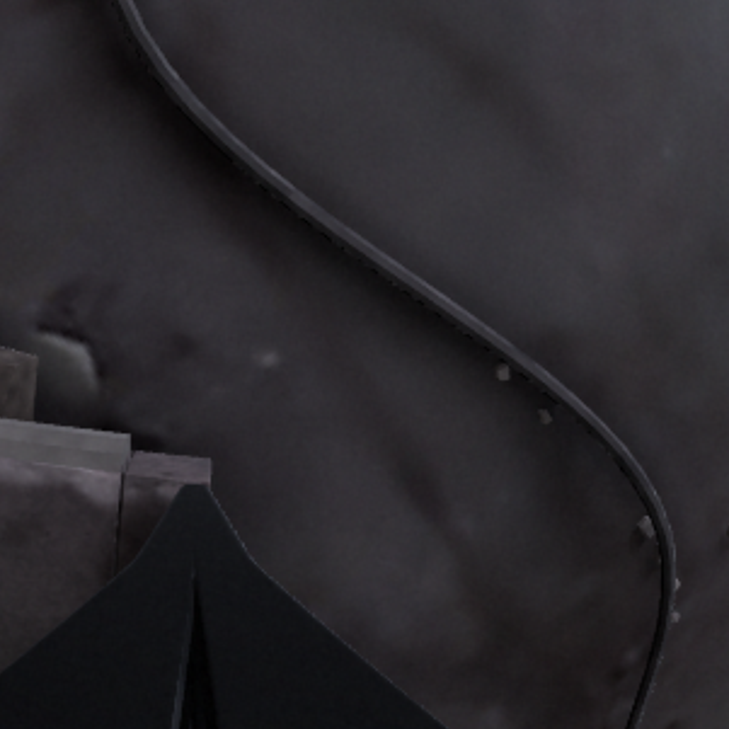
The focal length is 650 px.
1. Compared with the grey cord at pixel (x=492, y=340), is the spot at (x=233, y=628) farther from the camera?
no
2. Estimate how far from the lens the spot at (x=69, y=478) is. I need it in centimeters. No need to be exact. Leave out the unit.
11
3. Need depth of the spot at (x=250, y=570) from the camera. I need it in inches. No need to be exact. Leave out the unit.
3
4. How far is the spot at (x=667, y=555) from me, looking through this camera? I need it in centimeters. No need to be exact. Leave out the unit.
17
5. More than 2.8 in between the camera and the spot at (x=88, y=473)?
yes
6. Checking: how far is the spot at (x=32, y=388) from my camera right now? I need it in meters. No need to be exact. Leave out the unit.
0.13
